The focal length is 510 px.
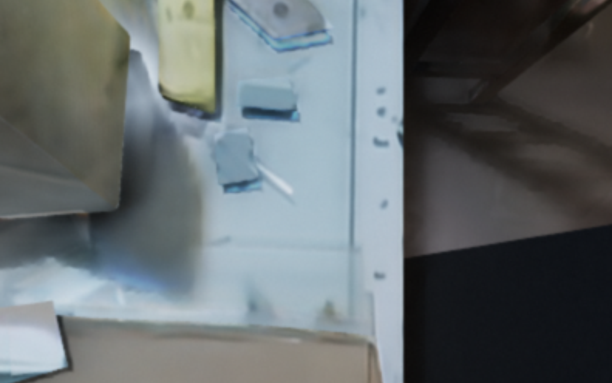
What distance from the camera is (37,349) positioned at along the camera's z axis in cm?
14.6

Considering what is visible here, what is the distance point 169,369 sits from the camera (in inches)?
5.99

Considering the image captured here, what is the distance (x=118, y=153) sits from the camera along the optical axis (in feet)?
0.516

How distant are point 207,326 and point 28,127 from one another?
0.267ft

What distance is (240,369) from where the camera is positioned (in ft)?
0.507

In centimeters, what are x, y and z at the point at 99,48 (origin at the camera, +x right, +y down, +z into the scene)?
(-6.0, -4.1, 14.3)

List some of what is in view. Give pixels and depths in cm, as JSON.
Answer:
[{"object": "grey pointed strip", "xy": [278, 0], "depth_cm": 17.8}]

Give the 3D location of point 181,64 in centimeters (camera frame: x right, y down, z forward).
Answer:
(-4.2, -4.3, 16.9)

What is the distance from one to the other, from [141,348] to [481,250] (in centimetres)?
31.6

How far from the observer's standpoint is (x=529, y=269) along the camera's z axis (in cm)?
33.9

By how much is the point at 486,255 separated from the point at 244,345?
0.948ft

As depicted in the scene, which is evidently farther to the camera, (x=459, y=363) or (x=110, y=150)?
(x=459, y=363)

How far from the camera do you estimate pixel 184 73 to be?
0.554 ft

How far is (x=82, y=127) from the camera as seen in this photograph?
0.432 ft

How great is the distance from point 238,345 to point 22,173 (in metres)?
0.081

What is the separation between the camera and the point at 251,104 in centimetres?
17.0

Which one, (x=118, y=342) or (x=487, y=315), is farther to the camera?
(x=487, y=315)
